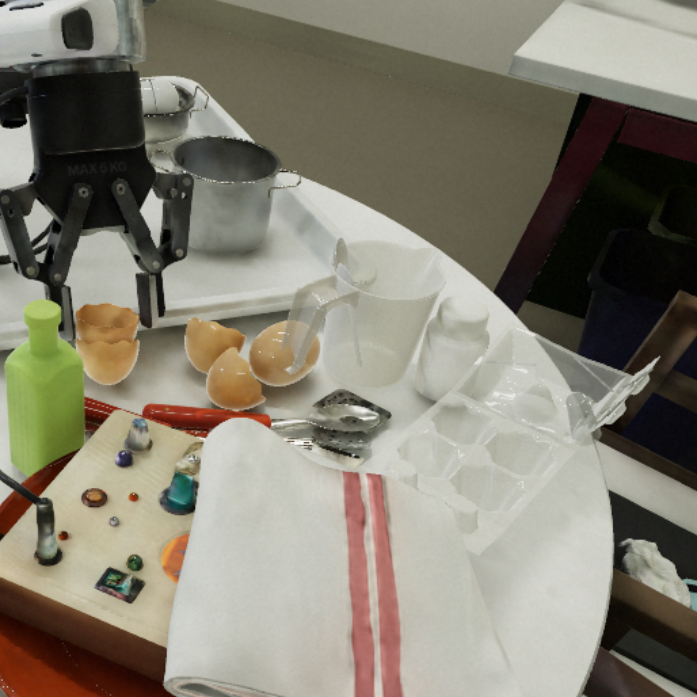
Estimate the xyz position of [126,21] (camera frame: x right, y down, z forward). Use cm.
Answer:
(-13.8, -20.2, 62.1)

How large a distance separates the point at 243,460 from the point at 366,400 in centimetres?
23.6

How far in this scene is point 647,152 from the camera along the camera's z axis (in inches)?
84.92

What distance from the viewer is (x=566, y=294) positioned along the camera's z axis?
236.3 centimetres

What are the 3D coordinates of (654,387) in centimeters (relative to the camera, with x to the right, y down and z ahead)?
(36.5, 5.0, 126.1)

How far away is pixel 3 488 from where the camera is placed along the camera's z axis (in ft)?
1.951

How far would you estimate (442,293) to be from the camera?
0.887m

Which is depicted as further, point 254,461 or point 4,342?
point 4,342

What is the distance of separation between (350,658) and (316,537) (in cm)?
6.6

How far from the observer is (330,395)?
732 mm

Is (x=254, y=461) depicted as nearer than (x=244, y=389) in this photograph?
Yes

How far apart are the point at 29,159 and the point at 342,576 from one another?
2.090 feet

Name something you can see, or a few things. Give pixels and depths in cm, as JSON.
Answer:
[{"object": "eggshell", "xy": [121, 323], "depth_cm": 71.1}, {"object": "clear plastic egg carton", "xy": [478, 431], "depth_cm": 69.1}, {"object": "white towel", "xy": [370, 612], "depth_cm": 48.2}]

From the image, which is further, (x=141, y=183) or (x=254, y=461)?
(x=141, y=183)

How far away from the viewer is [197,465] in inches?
22.25

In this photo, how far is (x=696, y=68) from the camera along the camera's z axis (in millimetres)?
1527

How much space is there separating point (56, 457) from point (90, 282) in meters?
0.239

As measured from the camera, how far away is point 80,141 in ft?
2.035
